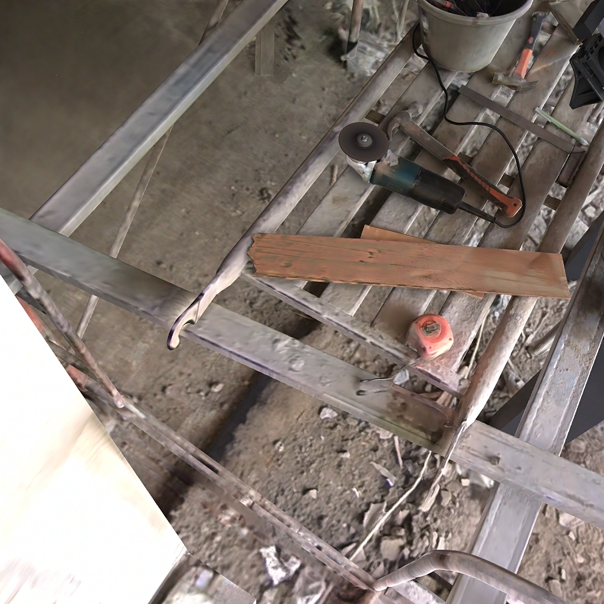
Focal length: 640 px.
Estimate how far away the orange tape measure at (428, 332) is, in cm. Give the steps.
Physical size ≈ 7.5 cm
Opposite edges: (420, 315), (438, 355)
Apparent size = sqrt((438 - 420)^2 + (355 - 315)^2) = 44 px
Depth = focal length * physical size / apparent size = 640 * 7.5 / 44 = 109.1 cm
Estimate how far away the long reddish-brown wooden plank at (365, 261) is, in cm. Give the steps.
Physical size ≈ 59.6 cm
Opposite edges: (246, 253), (566, 276)
Apparent size = sqrt((566 - 246)^2 + (276 - 253)^2) = 321 px
Depth = focal length * physical size / apparent size = 640 * 59.6 / 321 = 118.8 cm
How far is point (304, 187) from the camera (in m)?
1.274
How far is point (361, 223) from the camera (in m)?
2.365
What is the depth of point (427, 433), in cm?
108.7
